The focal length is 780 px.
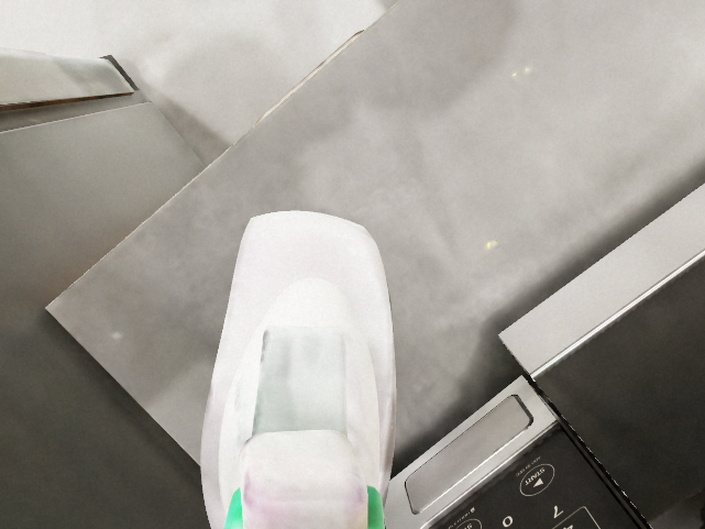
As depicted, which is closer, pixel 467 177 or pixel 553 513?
pixel 553 513

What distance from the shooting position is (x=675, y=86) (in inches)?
15.69

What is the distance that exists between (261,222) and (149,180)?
21.23 inches

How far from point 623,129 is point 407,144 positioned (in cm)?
10.7

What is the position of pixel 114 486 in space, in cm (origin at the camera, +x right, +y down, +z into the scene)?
(-10.9, 10.1, 34.8)

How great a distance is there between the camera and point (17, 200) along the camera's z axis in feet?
1.553

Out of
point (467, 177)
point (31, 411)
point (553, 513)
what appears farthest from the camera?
point (467, 177)

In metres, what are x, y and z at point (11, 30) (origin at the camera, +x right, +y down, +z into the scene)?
(-0.505, -0.346, 1.161)

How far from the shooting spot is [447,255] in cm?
40.9

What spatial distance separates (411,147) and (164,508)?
0.216 m

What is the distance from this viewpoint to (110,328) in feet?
1.326

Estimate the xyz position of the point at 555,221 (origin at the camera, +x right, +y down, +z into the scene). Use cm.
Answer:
(10.4, -2.1, 40.9)

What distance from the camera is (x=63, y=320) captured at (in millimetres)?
401

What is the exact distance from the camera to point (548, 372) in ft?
1.114

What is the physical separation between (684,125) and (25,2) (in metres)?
1.038

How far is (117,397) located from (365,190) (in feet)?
0.562

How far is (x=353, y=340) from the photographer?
232 millimetres

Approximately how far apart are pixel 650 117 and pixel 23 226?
0.349 m

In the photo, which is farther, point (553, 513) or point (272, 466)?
point (553, 513)

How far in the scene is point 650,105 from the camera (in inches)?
15.73

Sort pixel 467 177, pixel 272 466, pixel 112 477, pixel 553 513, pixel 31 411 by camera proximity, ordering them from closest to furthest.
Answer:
pixel 272 466, pixel 553 513, pixel 31 411, pixel 112 477, pixel 467 177

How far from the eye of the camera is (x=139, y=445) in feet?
1.296

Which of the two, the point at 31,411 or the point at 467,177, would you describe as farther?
the point at 467,177
